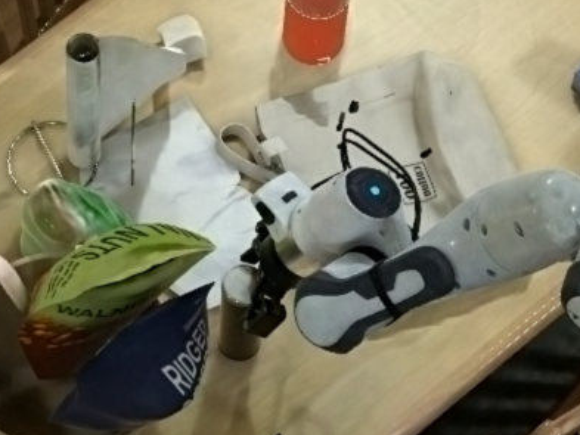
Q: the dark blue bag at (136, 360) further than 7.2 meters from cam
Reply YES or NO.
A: NO
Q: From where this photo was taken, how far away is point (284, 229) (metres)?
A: 3.67
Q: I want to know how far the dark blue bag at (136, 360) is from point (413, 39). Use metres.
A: 0.75
